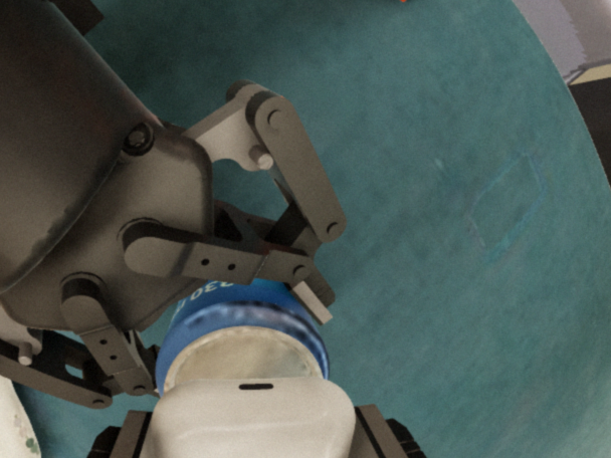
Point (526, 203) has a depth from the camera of 10.4 inches.
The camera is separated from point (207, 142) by 3.8 inches.
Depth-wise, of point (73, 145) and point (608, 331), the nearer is point (73, 145).
